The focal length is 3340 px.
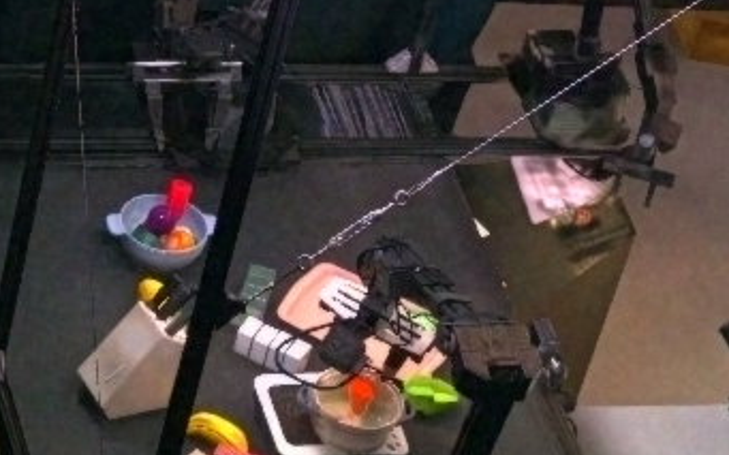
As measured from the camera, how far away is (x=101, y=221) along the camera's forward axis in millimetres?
4510

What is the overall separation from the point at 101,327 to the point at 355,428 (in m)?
0.394

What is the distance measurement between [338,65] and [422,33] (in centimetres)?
13.1

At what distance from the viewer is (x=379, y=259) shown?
3973 mm

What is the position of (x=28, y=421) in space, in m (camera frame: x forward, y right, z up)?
(4.178, -0.420, -0.244)

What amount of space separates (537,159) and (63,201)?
0.859m

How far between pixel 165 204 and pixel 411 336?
53.3 cm

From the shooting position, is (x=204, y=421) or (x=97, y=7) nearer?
(x=204, y=421)

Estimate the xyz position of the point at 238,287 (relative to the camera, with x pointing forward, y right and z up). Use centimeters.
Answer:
(446.8, -16.9, -8.0)

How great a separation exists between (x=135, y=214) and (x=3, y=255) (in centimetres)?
19.5

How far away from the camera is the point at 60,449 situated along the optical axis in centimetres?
415.3

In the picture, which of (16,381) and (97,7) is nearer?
(16,381)

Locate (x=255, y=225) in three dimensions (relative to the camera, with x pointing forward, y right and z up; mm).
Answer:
(4576, -150, 3)

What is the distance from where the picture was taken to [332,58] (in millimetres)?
4928

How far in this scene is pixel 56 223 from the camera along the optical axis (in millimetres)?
4486

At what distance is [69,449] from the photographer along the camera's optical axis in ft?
13.635

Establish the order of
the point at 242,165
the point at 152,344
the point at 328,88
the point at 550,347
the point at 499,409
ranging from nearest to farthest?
the point at 242,165
the point at 499,409
the point at 152,344
the point at 550,347
the point at 328,88

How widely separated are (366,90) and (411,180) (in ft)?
0.669

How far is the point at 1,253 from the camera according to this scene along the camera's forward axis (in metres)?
4.413

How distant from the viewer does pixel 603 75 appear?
4825 mm

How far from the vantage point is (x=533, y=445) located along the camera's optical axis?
4355mm

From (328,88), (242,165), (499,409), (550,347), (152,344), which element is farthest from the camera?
(328,88)
